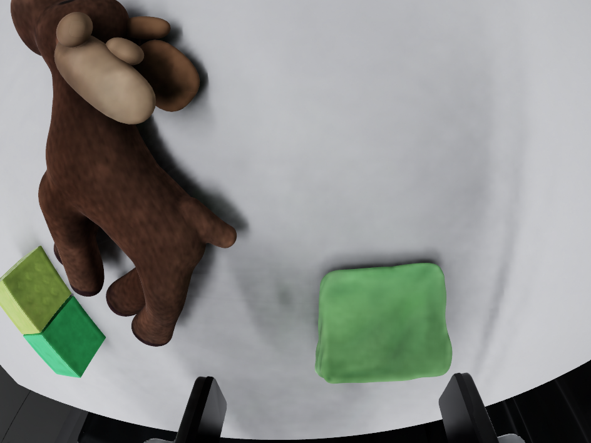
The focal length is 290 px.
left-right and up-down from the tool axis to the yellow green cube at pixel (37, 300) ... left: 24.1cm, down: 2.8cm
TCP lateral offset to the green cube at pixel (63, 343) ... left: 22.7cm
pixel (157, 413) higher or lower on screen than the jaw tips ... lower
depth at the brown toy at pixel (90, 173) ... 9.6cm
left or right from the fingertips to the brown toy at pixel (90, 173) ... left
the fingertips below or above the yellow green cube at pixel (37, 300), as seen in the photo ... below
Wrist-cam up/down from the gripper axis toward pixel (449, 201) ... up
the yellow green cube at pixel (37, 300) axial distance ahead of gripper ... 4.2cm
